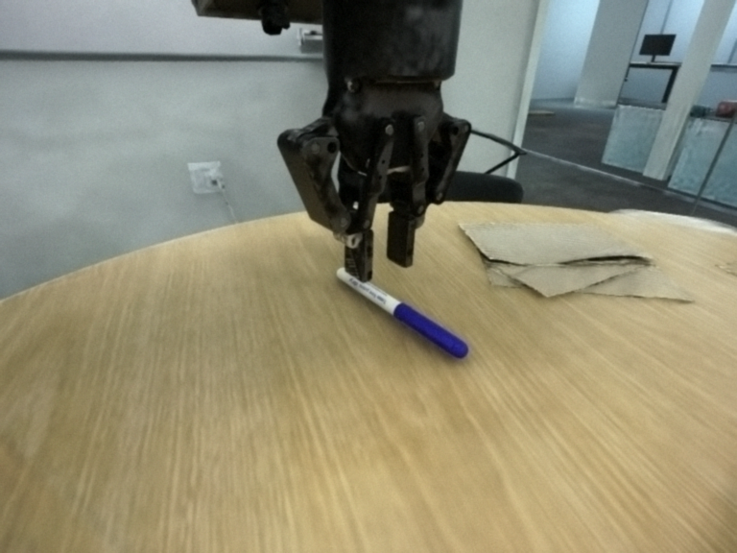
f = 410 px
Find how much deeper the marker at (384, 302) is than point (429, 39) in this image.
11 cm
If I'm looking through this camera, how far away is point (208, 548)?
16 cm
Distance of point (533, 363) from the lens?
26 cm
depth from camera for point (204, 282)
34 cm
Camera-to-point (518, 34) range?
176 cm
